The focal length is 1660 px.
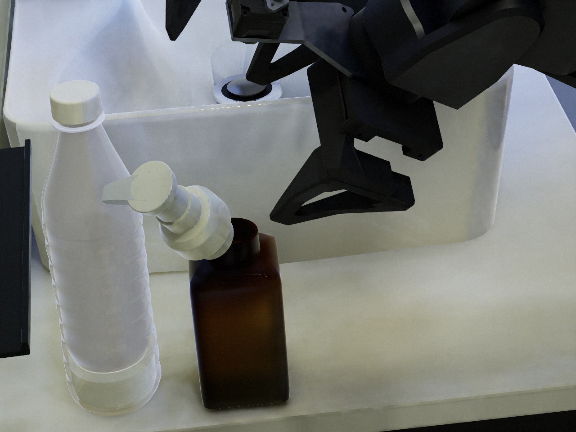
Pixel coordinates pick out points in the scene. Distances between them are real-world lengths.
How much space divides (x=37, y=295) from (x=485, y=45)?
0.492 meters

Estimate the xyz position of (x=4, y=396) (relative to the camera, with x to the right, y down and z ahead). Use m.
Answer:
(-0.190, 0.121, 1.111)

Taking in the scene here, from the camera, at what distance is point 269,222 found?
3.960 feet

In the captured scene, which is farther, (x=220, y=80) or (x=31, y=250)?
(x=220, y=80)

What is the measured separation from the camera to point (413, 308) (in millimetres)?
1170

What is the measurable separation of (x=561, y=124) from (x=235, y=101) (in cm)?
27.4

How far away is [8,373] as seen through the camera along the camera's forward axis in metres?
1.133

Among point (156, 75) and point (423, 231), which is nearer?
point (423, 231)

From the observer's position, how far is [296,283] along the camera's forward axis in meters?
1.206

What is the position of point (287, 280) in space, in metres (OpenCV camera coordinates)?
(0.000, 0.047, 1.210)

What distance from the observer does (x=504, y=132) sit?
120.7 cm

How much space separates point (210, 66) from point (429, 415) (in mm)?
487

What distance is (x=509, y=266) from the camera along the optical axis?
1210mm

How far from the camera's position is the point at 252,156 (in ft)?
3.852

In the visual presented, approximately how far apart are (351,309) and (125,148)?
195mm

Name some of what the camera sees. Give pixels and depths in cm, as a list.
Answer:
- brown dispenser bottle (225, 291): 103.3 cm
- white capped bottle (73, 108): 97.9 cm

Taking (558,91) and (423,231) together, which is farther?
(558,91)

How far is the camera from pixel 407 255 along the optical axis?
1.230m
